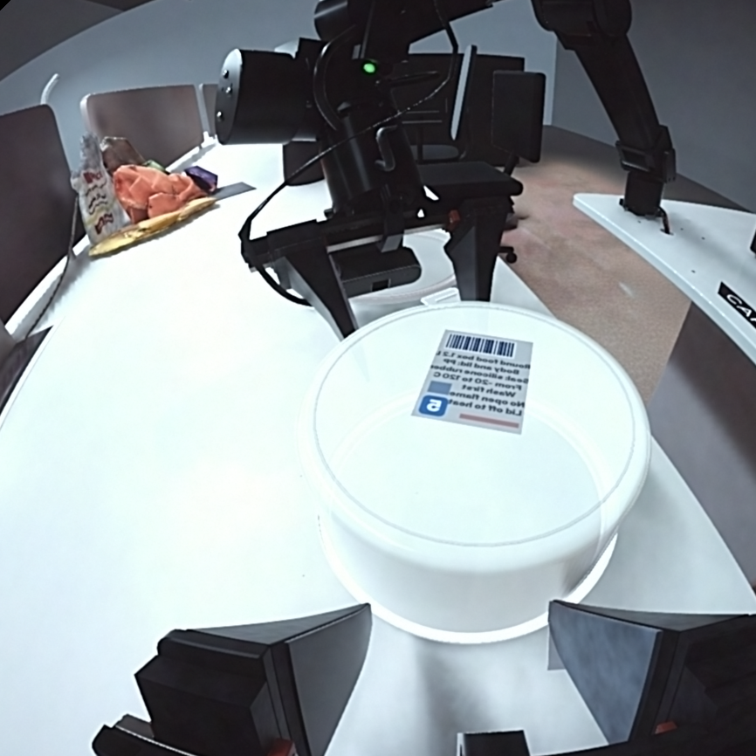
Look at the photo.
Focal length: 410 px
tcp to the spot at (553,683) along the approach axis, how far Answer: approx. 0.3 in
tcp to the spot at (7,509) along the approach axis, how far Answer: approx. 2.2 in
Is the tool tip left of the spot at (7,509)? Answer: no
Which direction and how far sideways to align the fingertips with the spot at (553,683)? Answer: right 1.6 in
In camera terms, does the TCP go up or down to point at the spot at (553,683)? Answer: down
